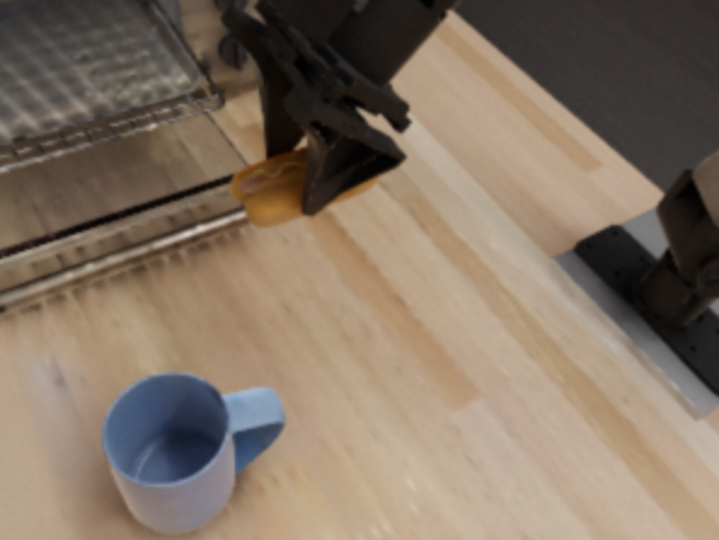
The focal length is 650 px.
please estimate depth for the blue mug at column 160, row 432 49.5 cm.
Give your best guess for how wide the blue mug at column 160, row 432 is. 9.8 cm.
